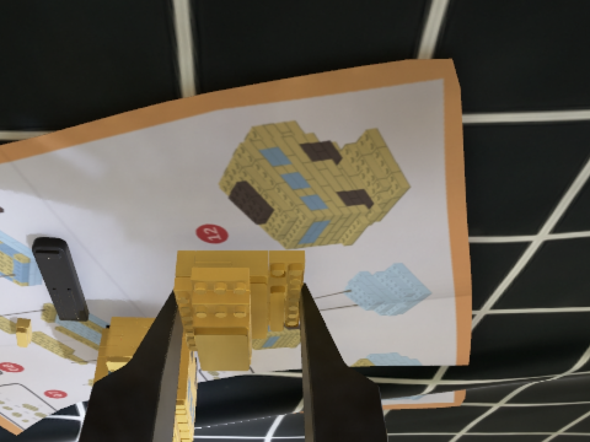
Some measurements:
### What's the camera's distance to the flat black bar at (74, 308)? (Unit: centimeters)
17.5

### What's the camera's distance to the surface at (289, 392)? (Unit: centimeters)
22.8

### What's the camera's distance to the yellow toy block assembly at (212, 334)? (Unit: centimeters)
12.4

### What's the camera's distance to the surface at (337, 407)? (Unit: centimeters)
10.7

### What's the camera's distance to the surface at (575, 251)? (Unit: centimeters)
16.7

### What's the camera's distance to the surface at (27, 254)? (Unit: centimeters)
15.9

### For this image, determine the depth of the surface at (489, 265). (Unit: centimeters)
17.2

